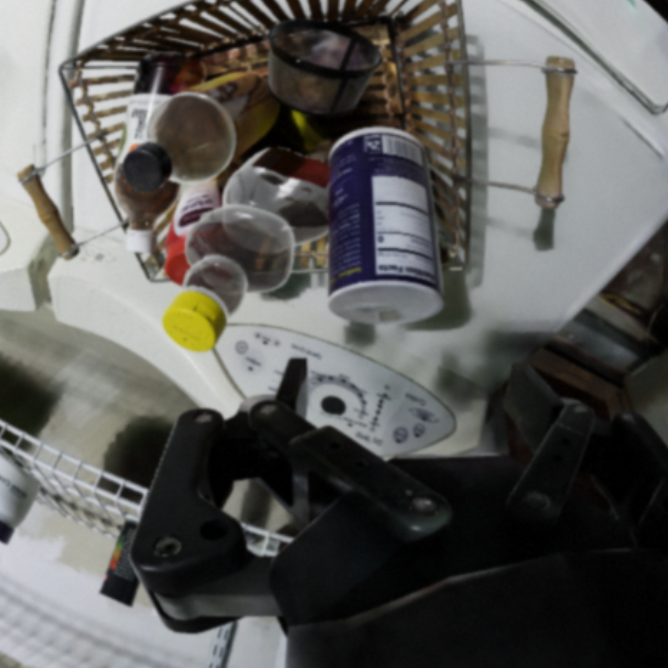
the small mesh container seen at [336, 70] or the spot at [665, 231] farther away: The spot at [665, 231].
the spot at [290, 307] or the basket seen at [244, 52] farther away: The spot at [290, 307].
the spot at [379, 40] or the spot at [359, 578] farther away: The spot at [379, 40].
the spot at [542, 515] or the spot at [145, 460] farther away: The spot at [145, 460].
the spot at [630, 109] camera depth: 0.27m.
direct distance the spot at [665, 231]–the basket seen at [244, 52]: 1.58m.
